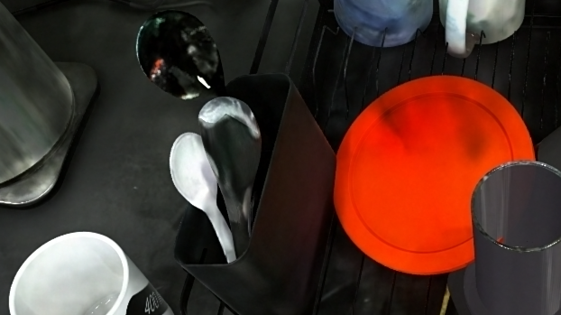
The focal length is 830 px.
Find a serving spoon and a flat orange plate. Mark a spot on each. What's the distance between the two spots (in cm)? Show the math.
Serving spoon: at (179, 57), depth ≈ 55.9 cm
Flat orange plate: at (403, 142), depth ≈ 64.0 cm
Offset across the image ≈ 16.0 cm
Depth offset = 64.0 - 55.9 = 8.1 cm
Straight-line distance = √(offset across the image² + depth offset²) = √(16.0² + 8.1²) = 17.9 cm
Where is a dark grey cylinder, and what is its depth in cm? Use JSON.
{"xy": [529, 284], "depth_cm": 50.9}
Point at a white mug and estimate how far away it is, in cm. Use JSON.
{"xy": [71, 313], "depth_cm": 66.0}
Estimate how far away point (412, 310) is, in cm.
63.3
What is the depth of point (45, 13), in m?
0.881
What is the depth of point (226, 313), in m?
0.675
